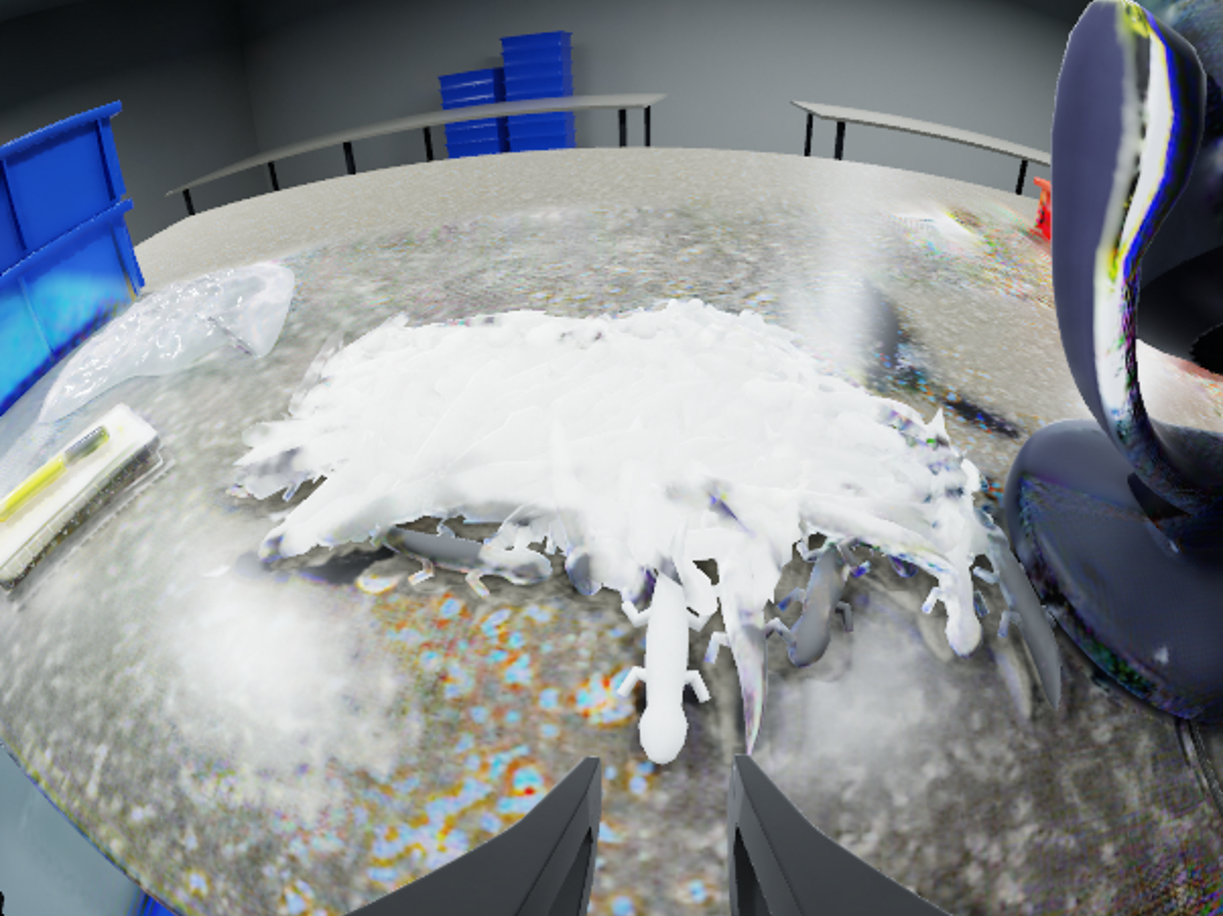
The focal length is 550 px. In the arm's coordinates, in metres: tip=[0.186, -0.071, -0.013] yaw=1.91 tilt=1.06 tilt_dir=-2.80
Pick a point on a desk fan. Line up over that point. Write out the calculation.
Desk fan: at (1102, 502)
Going straight down, the gripper lands at: (662, 826)
Offset right in the picture: about 0.182 m
Offset up in the picture: about 0.100 m
Picture right, in the arm's axes = (cos(yaw), sin(yaw)) = (cos(1.91), sin(1.91)) = (-0.333, 0.943)
Picture up, in the arm's axes = (-sin(yaw), cos(yaw)) = (-0.943, -0.333)
Move = offset right * picture right + offset up * picture up = 0.182 * (-0.333, 0.943) + 0.100 * (-0.943, -0.333) = (-0.155, 0.138) m
Goal = tip + move = (0.186, -0.071) + (-0.155, 0.138) = (0.031, 0.067) m
Length of the move = sqrt((-0.155)^2 + 0.138^2) = 0.208 m
Already lined up (within 0.02 m)? 0.208 >= 0.02, so no
